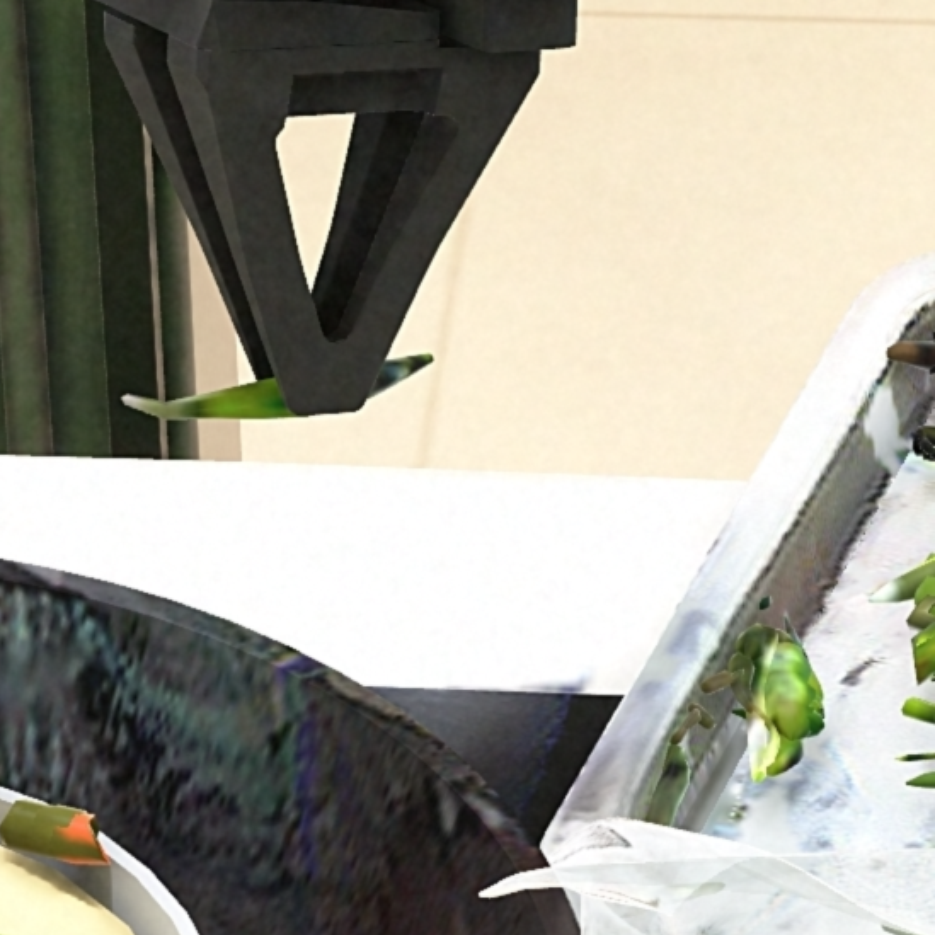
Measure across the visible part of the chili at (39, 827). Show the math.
Actual span: about 1.9 cm
Edge pixels: (3, 819), (98, 841)
Span in pixels = sqrt((98 - 3)^2 + (841 - 819)^2) = 98 px
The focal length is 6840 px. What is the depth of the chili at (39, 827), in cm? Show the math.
Distance from the camera = focal length * actual span / span in pixels = 6840 * 1.9 / 98 = 132.6 cm
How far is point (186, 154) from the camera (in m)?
1.272
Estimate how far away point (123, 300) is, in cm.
208.0
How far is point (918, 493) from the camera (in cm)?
154.3
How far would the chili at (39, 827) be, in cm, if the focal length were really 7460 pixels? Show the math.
Distance from the camera = focal length * actual span / span in pixels = 7460 * 1.9 / 98 = 144.6 cm
